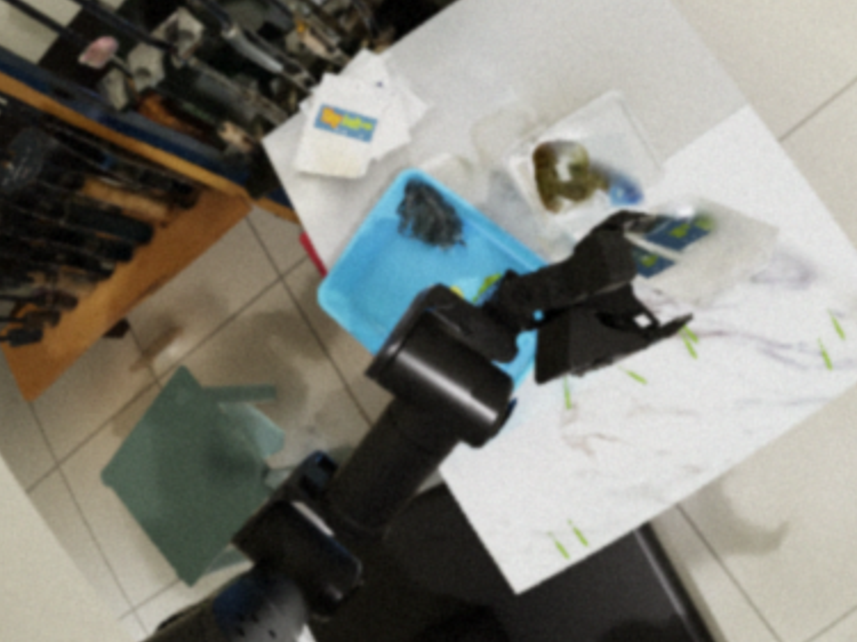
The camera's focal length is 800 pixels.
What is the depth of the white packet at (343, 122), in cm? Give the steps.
Physical size ~ 14.0 cm
Endpoints: (325, 173), (358, 82)
Apparent size = sqrt((358 - 325)**2 + (173 - 82)**2) = 97 px
Distance = focal length * physical size / apparent size = 800 * 14.0 / 97 = 115.5 cm
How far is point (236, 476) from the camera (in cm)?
122.5
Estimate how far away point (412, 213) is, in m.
1.09
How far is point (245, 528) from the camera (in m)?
0.71
